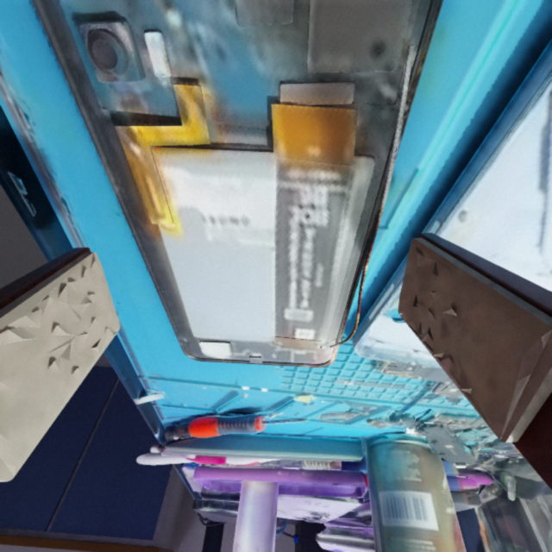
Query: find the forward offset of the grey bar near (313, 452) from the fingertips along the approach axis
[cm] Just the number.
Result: 7.5
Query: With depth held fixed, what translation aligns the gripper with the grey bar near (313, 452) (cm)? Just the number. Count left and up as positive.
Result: (-3.9, -19.3)
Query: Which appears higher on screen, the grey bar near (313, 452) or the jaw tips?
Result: the jaw tips
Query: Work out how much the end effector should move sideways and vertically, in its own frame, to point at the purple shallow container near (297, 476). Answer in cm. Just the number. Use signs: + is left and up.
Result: (-2.9, -24.7)
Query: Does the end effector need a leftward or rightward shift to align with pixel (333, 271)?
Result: right
